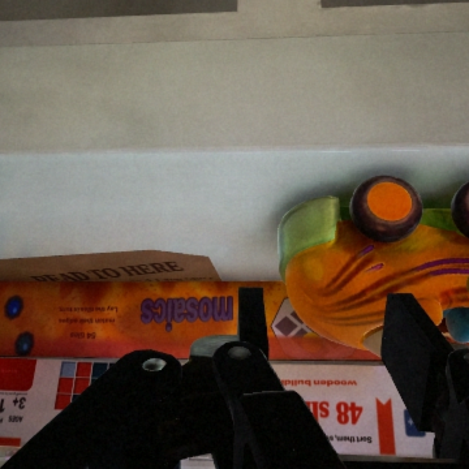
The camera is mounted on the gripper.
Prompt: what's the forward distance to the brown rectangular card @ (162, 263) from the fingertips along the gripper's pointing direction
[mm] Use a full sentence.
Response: Along the gripper's pointing direction, the brown rectangular card @ (162, 263) lies ahead of the fingertips by 162 mm.

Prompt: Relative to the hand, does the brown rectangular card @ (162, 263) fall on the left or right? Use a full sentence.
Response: In this image, the brown rectangular card @ (162, 263) sits on the gripper's left.

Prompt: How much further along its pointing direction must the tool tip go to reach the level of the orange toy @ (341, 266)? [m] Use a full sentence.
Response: The fingertips would come level with the orange toy @ (341, 266) after a forward move of 0.066 m.

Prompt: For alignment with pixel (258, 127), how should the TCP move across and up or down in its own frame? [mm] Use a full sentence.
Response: The alignment correction needed for pixel (258, 127) in the end effector's frame is 16 mm left and 47 mm up.

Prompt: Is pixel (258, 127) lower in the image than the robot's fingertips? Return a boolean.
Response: False.

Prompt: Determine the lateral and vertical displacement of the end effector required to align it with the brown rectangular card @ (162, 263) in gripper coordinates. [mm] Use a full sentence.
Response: In the gripper frame, pointing the fingers straight at the brown rectangular card @ (162, 263) calls for a shift of 68 mm left and 44 mm down.

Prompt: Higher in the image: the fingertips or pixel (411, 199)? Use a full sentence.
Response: In the image, pixel (411, 199) appears higher than the fingertips.

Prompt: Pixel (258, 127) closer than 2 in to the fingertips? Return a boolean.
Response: false

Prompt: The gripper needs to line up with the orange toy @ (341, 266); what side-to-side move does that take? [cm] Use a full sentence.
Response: The left/right gap between the gripper fingers and the orange toy @ (341, 266) measures 1.9 cm right.

